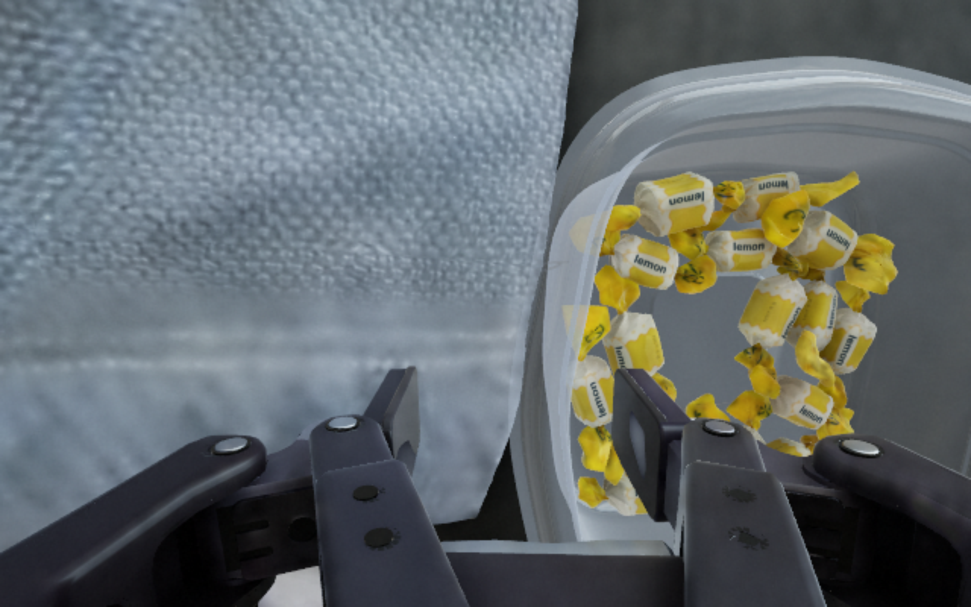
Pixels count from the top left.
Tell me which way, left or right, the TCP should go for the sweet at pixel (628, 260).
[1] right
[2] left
1

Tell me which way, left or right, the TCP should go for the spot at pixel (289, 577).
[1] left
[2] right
1

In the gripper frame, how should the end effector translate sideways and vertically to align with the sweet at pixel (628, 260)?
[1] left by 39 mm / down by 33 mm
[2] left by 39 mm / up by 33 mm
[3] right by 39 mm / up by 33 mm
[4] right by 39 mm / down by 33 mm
3

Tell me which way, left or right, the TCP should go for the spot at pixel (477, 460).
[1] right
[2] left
2

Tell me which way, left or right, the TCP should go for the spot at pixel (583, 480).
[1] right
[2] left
1

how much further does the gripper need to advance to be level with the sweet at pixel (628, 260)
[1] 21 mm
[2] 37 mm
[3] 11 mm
2

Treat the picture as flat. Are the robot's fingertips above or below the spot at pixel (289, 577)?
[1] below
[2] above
2

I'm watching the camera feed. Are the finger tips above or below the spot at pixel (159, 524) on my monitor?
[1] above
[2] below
1

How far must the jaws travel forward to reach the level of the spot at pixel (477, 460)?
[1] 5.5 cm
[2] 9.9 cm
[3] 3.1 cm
3

